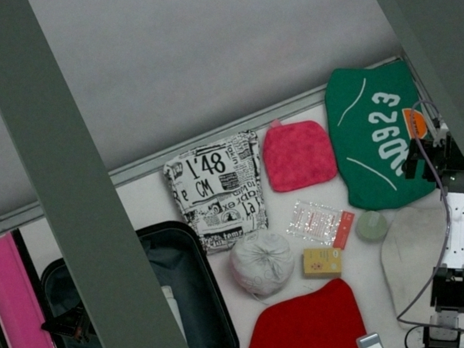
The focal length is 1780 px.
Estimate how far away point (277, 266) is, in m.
4.359
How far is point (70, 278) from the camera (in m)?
4.429
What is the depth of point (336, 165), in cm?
453.3
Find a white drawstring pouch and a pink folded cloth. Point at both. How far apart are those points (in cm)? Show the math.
White drawstring pouch: at (271, 252), depth ~ 435.1 cm
Pink folded cloth: at (293, 165), depth ~ 454.1 cm
Difference across the image ~ 22.4 cm
Depth difference = 454.1 - 435.1 = 19.0 cm
Total distance = sqrt(difference across the image**2 + depth difference**2) = sqrt(22.4**2 + 19.0**2) = 29.4 cm
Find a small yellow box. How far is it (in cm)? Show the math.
Position in the image: (322, 259)
Edge pixels: (303, 263), (341, 262)
Apparent size = sqrt((341 - 303)**2 + (263 - 262)**2) = 38 px
Physical size ~ 9.3 cm
Distance from the camera = focal length * physical size / apparent size = 1780 * 9.3 / 38 = 435.6 cm
